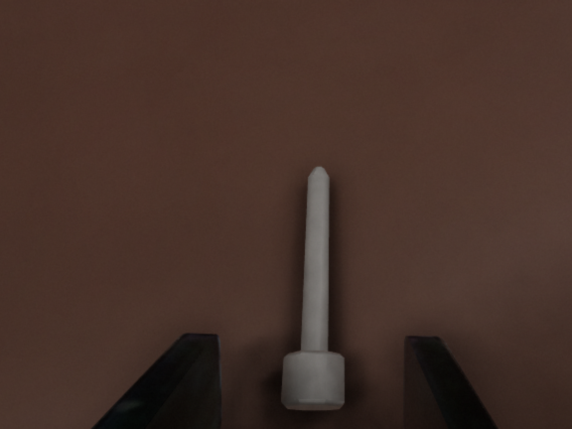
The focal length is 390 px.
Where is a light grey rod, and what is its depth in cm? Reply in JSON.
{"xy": [310, 382], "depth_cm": 7.8}
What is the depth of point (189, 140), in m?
0.122
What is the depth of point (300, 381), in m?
0.078
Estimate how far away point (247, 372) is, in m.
0.091
